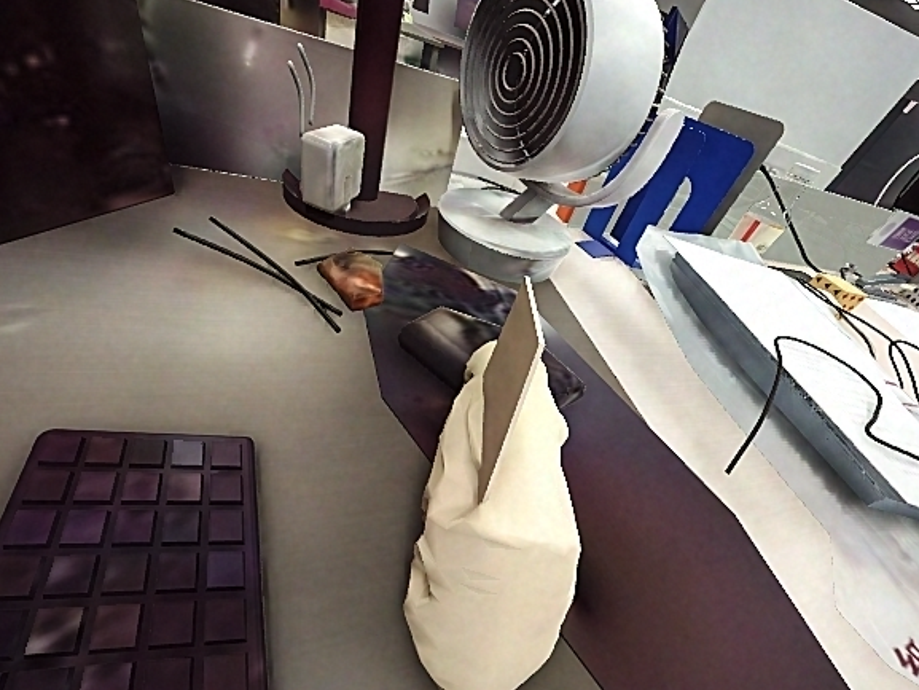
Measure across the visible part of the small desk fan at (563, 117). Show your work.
Physical size ≈ 23.5 cm
Edges: (458, 101), (676, 135)
Size in pixels = √((676 − 458)² + (135 − 101)²) = 221 px
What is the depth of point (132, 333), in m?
0.25
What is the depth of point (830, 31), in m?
0.73
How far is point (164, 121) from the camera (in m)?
0.41
